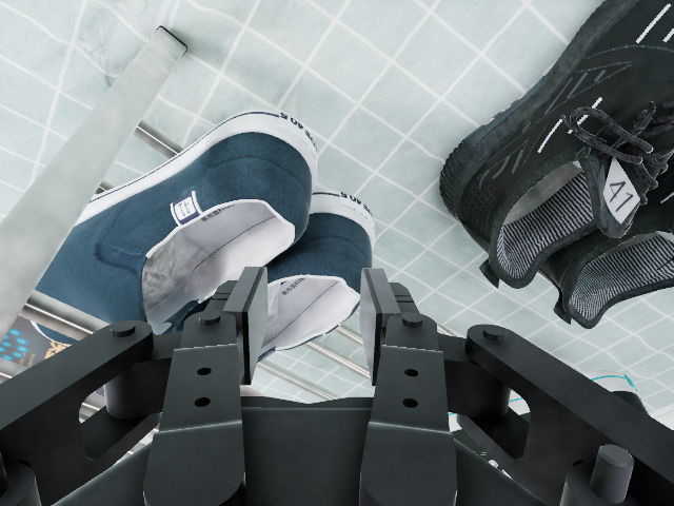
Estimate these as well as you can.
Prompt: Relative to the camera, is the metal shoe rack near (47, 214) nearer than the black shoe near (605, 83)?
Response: Yes

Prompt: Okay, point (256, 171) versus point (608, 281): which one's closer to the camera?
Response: Of point (256, 171) and point (608, 281), the lower depth value goes to point (256, 171).

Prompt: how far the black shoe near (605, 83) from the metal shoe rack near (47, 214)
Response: From the black shoe near (605, 83) to the metal shoe rack near (47, 214) it is 0.310 meters.

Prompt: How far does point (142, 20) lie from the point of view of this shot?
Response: From where the picture was taken, point (142, 20) is about 0.314 meters away.

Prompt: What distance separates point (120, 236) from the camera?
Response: The estimated depth of point (120, 236) from the camera is 0.286 meters.

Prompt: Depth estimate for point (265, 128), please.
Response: The estimated depth of point (265, 128) from the camera is 0.262 meters.

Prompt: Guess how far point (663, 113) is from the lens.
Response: Point (663, 113) appears at a camera distance of 0.277 meters.

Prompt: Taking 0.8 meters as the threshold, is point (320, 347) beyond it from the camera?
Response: No

